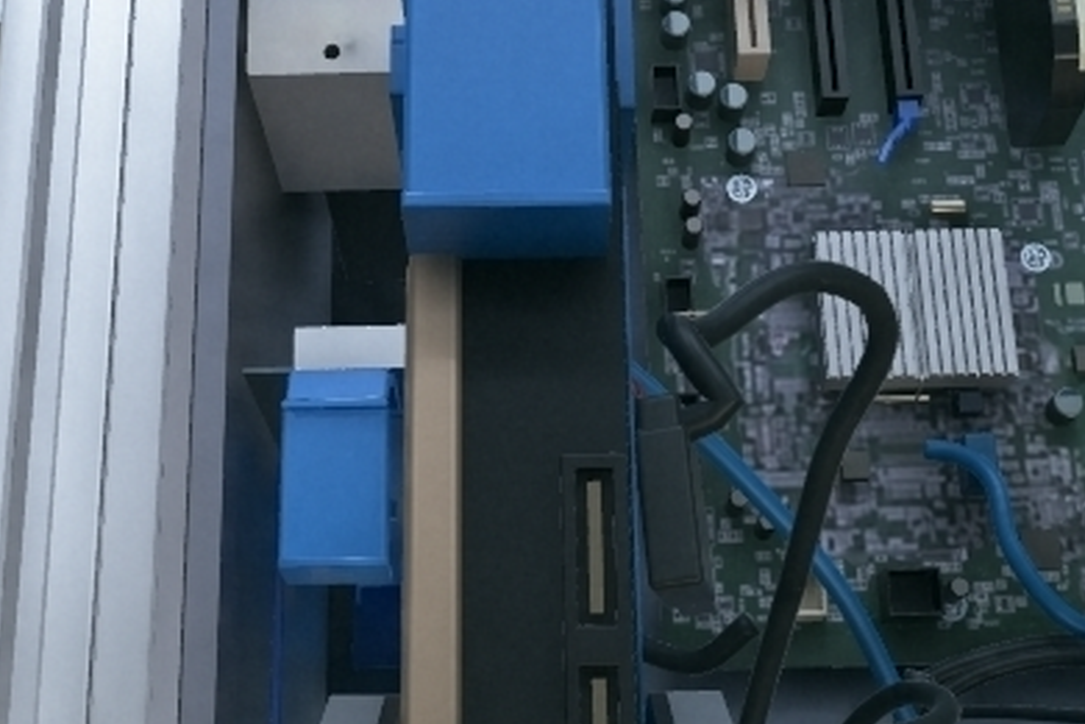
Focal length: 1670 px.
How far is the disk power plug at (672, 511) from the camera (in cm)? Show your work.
Real size ≈ 3.2 cm
Edges: (659, 393), (685, 615)
Size in the image = √((685 - 659)² + (615 - 393)²) = 224 px
Distance from the camera = focal length × real size / size in the image = 1670 × 3.2 / 224 = 23.9 cm
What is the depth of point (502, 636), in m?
0.141
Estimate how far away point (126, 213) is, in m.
0.482
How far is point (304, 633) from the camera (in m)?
0.384
